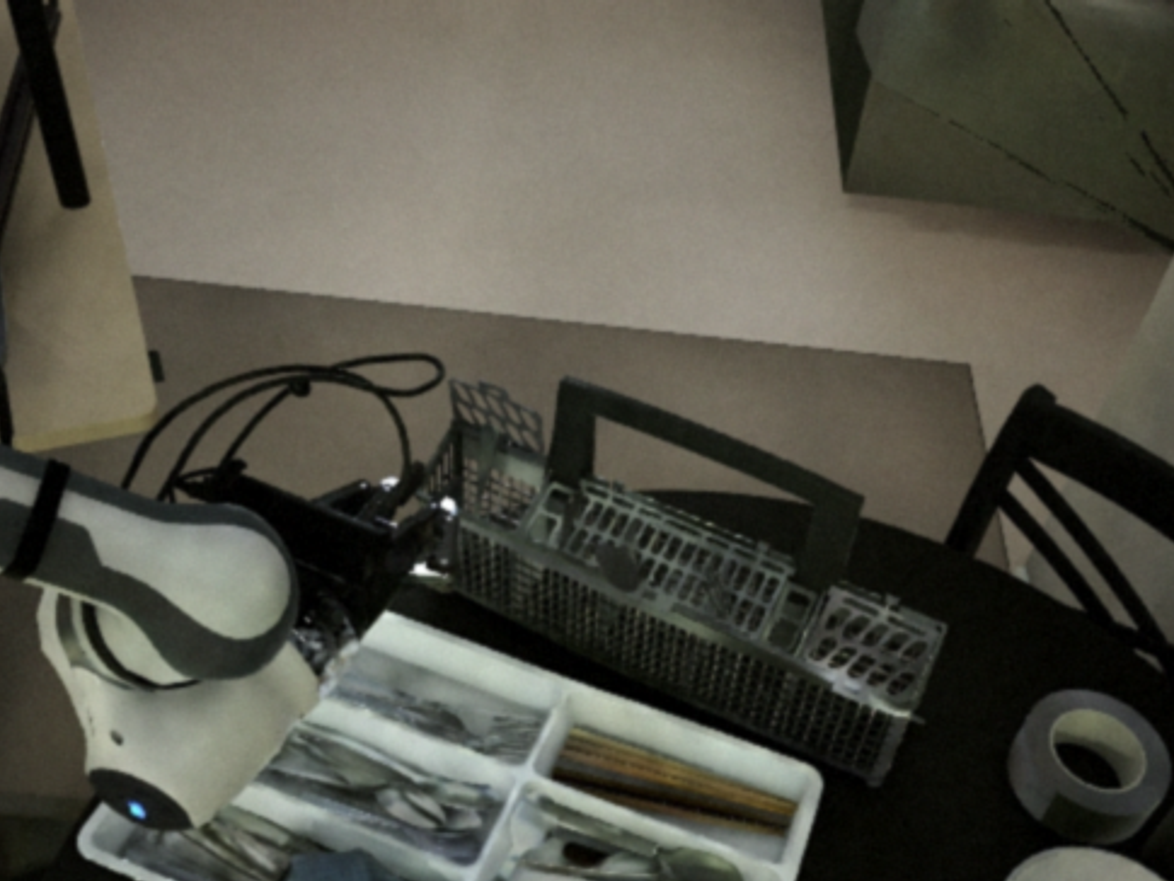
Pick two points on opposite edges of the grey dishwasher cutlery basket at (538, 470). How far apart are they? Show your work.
Physical size ≈ 46.4 cm
Edge pixels: (438, 447), (931, 669)
Apparent size = sqrt((931 - 438)^2 + (669 - 447)^2) = 541 px
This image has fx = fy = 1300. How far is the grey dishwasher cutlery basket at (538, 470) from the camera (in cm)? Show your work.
Depth = focal length * physical size / apparent size = 1300 * 46.4 / 541 = 111.5 cm
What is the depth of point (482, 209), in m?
2.866
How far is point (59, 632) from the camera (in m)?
0.778
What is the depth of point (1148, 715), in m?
1.167
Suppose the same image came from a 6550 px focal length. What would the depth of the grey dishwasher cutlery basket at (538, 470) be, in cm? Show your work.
Depth = focal length * physical size / apparent size = 6550 * 46.4 / 541 = 561.8 cm
